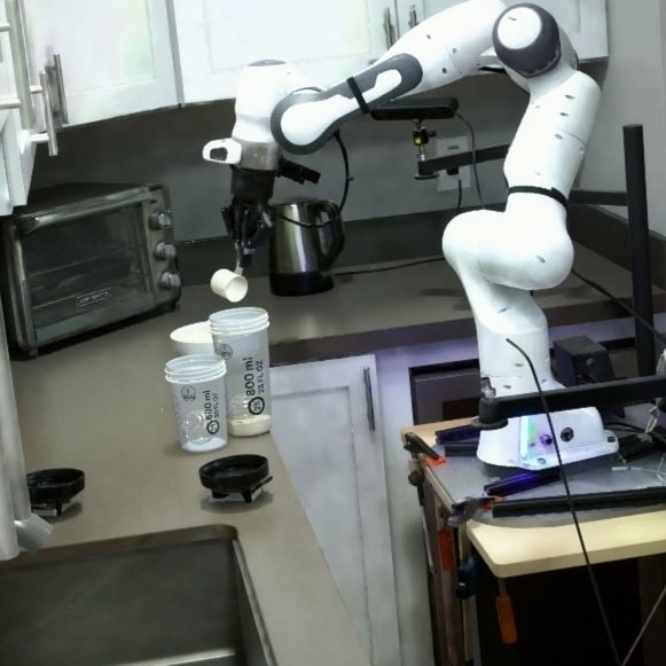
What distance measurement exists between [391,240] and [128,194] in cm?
71.0

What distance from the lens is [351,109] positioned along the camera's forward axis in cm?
259.7

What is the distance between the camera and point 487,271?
2.497 metres

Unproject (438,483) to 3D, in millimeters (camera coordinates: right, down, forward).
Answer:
(171, 243, 2622)

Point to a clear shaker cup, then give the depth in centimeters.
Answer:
(242,365), 247.6 centimeters

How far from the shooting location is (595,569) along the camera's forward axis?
330.7 cm

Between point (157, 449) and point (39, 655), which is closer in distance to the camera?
point (39, 655)

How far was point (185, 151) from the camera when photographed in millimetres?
3630

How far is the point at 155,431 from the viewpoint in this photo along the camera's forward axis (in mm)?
2583

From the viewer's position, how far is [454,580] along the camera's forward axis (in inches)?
128.40

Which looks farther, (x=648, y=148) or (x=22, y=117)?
(x=648, y=148)

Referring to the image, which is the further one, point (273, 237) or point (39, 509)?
point (273, 237)

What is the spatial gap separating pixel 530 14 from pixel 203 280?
54.47 inches

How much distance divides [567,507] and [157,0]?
4.591 feet

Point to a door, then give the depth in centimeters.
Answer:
(12, 135), 206.6 centimeters

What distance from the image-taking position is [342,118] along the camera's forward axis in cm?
260.1

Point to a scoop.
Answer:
(222,280)

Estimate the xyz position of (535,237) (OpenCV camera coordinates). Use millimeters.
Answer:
(302, -142, 2413)

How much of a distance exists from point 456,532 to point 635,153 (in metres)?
0.863

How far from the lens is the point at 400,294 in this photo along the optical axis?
3.394m
